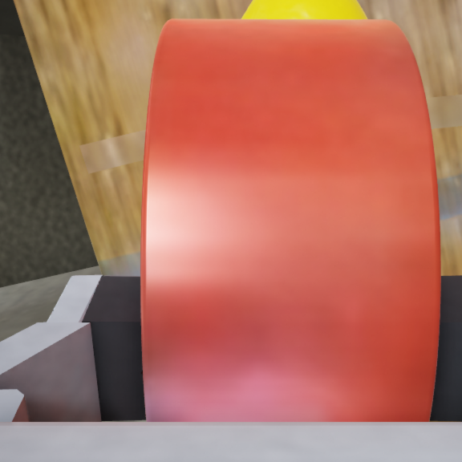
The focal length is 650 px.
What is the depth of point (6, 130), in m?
1.167
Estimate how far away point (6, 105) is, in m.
1.155
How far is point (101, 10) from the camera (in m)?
0.277
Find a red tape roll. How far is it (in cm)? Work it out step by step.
Location: (290, 111)
Endpoints: (141, 220), (439, 220)
Span in the image = 439 - 141 = 298 px
True span: about 4.0 cm
Depth = focal length * true span / span in the image = 650 * 4.0 / 298 = 8.7 cm
